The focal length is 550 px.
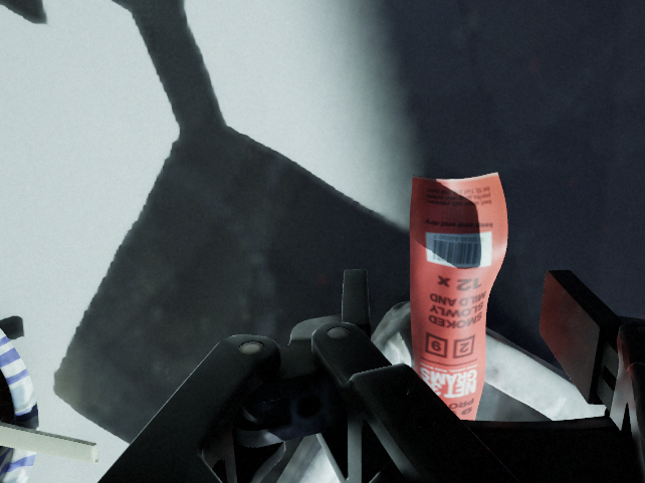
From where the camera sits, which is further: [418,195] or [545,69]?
[545,69]

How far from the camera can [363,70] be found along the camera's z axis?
0.282 m

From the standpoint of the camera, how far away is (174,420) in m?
0.092

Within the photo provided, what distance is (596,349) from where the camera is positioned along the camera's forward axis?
0.413 ft

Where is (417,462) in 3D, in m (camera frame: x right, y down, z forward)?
(0.013, 0.031, 0.075)

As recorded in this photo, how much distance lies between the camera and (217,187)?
29.6cm

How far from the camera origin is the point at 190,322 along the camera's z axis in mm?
308

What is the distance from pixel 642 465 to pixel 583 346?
6.1cm

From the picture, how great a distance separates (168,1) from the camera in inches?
11.16

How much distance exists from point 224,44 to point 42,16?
95 millimetres

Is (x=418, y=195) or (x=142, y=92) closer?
(x=418, y=195)

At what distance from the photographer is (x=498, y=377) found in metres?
0.212

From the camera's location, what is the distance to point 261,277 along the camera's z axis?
301 mm

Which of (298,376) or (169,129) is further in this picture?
(169,129)

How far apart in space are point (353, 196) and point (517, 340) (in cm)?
12.1

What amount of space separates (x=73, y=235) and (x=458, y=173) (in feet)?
0.691

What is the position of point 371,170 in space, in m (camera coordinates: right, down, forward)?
(0.026, -0.038, 0.289)

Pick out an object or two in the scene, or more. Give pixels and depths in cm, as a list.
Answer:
- white spoon (45, 442): 27.3 cm
- red packet (453, 218): 17.6 cm
